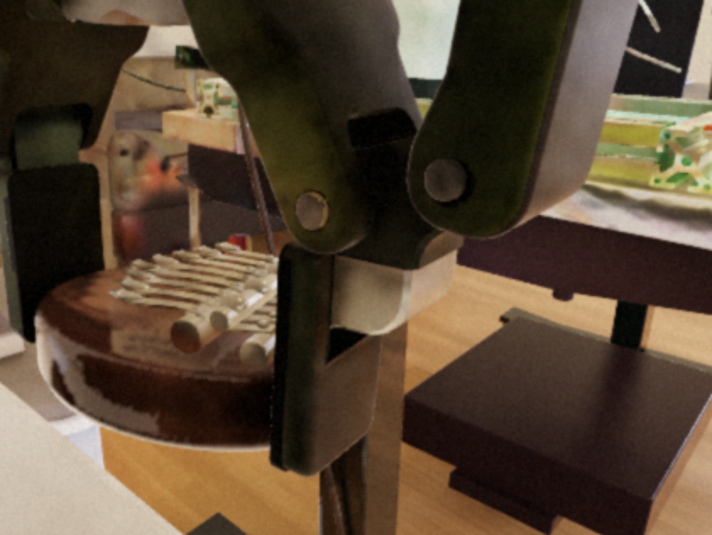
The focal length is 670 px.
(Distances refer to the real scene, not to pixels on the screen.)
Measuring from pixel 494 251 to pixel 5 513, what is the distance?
39.8 cm

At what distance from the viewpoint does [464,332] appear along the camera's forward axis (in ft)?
6.78

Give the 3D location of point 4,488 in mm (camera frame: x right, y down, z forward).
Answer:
(-177, 112, 318)

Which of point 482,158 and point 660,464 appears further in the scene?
point 660,464

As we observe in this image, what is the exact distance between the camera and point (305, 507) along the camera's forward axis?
1.25 meters

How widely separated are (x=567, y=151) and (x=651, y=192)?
1.412 feet

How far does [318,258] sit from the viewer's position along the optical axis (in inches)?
3.55

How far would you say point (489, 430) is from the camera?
1.12 meters

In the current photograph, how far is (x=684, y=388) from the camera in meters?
1.31

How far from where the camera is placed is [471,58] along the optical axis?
0.07m

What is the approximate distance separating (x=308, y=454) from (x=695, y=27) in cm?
82.6

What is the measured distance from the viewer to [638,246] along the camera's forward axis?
1.606 ft

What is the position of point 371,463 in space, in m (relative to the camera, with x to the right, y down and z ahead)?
(0.015, 0.204, 0.696)

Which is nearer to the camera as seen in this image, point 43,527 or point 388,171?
point 388,171

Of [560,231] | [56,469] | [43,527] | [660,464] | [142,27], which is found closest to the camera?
[142,27]

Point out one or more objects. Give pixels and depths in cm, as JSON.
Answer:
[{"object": "thumb piano", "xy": [144, 349], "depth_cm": 11.3}]

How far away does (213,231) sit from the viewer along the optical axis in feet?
6.78

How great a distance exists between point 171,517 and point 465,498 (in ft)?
1.87
